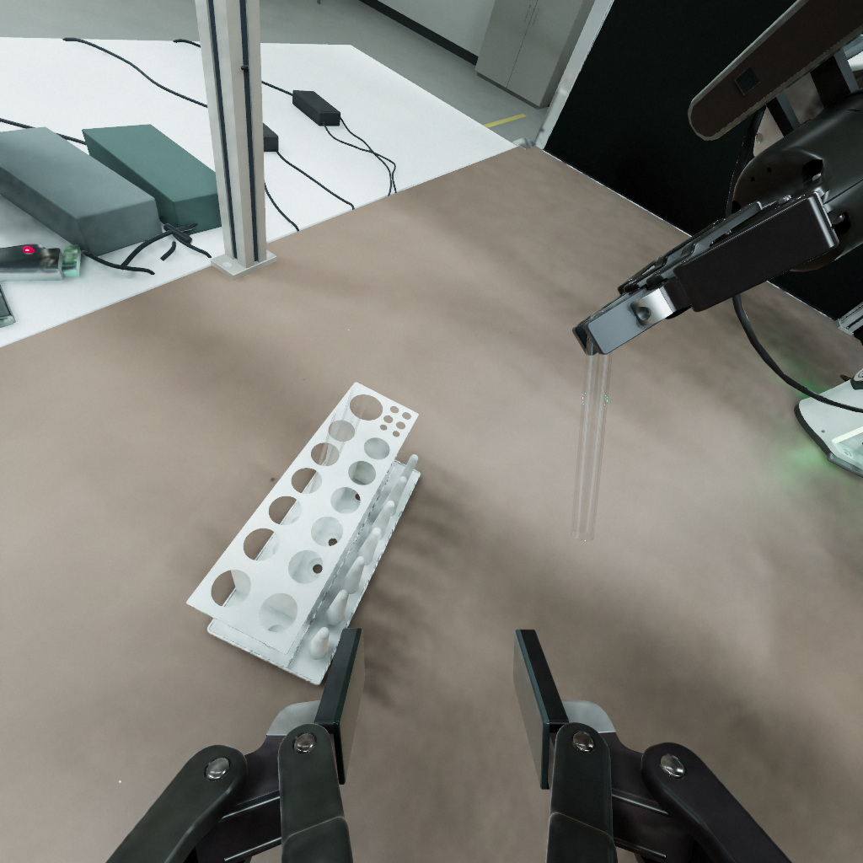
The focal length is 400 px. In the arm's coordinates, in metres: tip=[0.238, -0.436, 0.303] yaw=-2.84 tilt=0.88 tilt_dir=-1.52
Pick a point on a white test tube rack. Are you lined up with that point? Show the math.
White test tube rack: pixel (276, 598)
Going straight down, the gripper lands at: (349, 693)
Offset right in the image: about -0.070 m
Offset up in the image: about 0.058 m
Image right, in the arm's axes = (cos(yaw), sin(yaw)) = (cos(-2.84), sin(-2.84)) = (-0.955, -0.297)
Image up, in the arm's axes = (-sin(yaw), cos(yaw)) = (0.297, -0.955)
Move = offset right * image right + offset up * image up = -0.070 * (-0.955, -0.297) + 0.058 * (0.297, -0.955) = (0.084, -0.035) m
New position = tip + move = (0.238, -0.436) + (0.084, -0.035) = (0.322, -0.471) m
Distance to move = sqrt(0.084^2 + (-0.035)^2) = 0.091 m
Lined up (within 0.02 m)? 0.091 >= 0.02, so no
